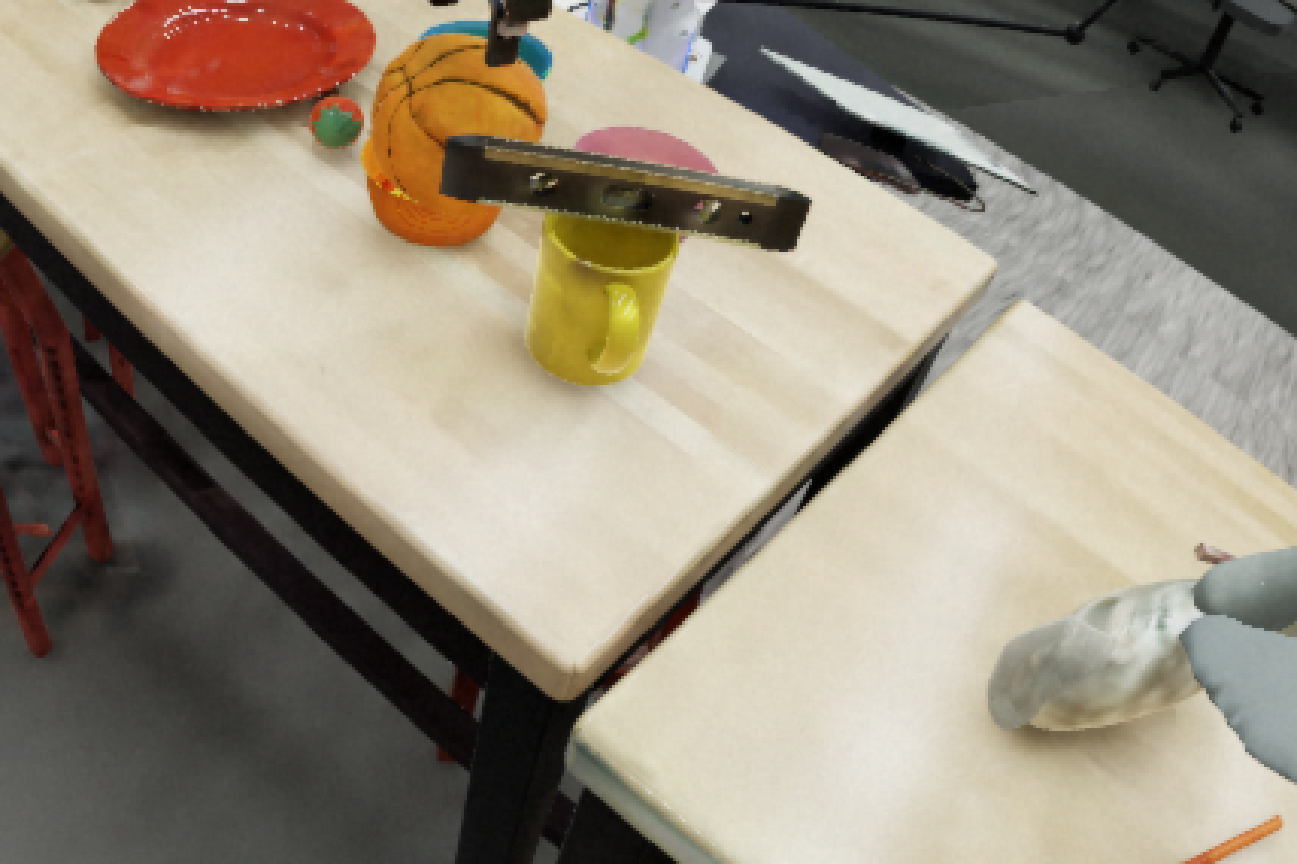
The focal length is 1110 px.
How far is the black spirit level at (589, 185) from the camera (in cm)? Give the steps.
Real size ~ 23.1 cm
Opposite edges: (442, 162), (805, 221)
Apparent size = sqrt((805 - 442)**2 + (221 - 162)**2) = 368 px
Distance = focal length * real size / apparent size = 1110 * 23.1 / 368 = 69.7 cm
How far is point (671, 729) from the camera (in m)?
0.57
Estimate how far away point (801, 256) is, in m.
0.90
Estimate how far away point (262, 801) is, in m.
1.43
